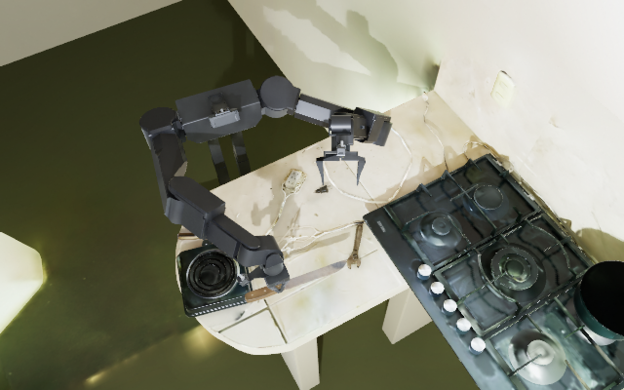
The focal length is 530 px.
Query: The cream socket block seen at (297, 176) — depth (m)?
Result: Roughly 1.9 metres.
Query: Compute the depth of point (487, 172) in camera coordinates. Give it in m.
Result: Roughly 1.9 metres.
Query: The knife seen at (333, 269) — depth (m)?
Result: Roughly 1.6 metres.
